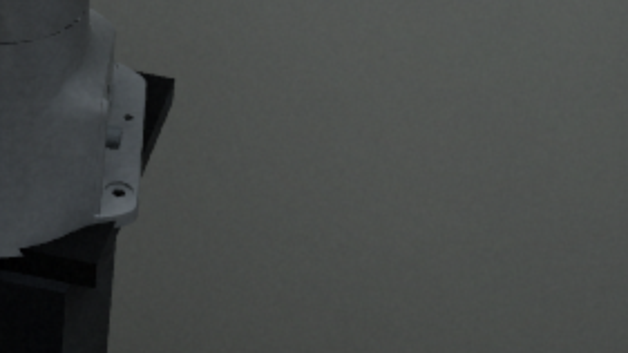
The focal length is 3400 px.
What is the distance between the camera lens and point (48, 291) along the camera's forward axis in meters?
1.99

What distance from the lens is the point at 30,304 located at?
2.00 metres

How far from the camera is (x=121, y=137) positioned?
208.2 centimetres

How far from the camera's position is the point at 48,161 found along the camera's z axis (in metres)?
1.97

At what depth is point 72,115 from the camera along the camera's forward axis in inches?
77.45

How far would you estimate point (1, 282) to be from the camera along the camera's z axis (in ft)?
6.53

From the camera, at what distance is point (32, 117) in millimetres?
1952

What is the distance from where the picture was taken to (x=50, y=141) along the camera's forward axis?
1967mm

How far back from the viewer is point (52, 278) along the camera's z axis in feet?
6.54
